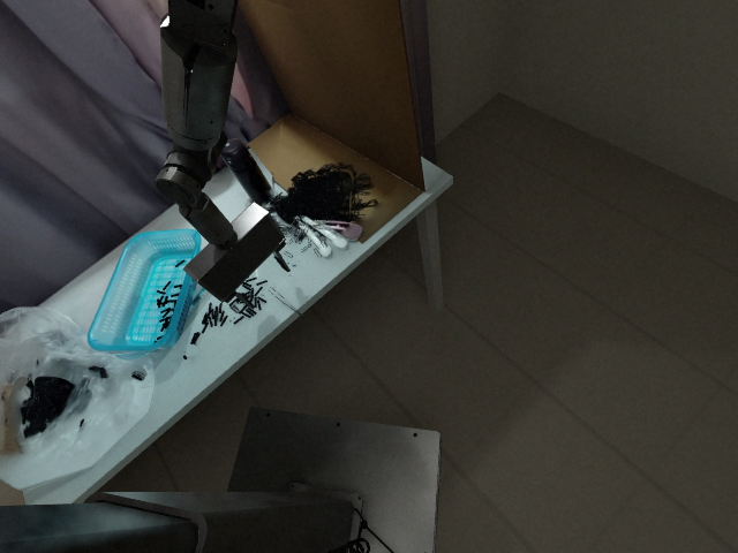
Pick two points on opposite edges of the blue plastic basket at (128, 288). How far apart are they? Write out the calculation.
Physical size ≈ 29.2 cm
Opposite edges: (128, 351), (169, 230)
Apparent size = √((169 − 128)² + (351 − 230)²) = 128 px
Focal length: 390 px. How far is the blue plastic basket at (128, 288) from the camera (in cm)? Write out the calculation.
Depth = focal length × physical size ÷ apparent size = 390 × 29.2 ÷ 128 = 89.0 cm
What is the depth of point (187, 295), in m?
0.859
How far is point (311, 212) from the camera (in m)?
0.918
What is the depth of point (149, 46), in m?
0.786
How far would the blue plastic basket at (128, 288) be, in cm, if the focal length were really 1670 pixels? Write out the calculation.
Depth = focal length × physical size ÷ apparent size = 1670 × 29.2 ÷ 128 = 381.0 cm
